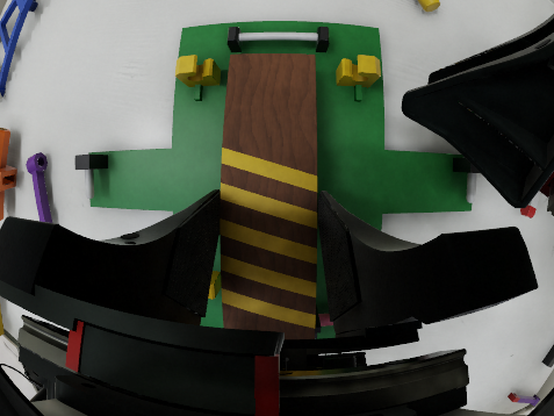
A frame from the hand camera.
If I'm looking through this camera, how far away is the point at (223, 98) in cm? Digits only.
17.7

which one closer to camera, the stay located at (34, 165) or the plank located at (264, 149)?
plank

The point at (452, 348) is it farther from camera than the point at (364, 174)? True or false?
true

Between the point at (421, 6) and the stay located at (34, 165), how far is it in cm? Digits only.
40.2

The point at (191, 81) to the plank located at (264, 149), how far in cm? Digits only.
8.0

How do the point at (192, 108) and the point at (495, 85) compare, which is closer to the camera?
point at (495, 85)

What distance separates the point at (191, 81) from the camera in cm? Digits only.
16.4

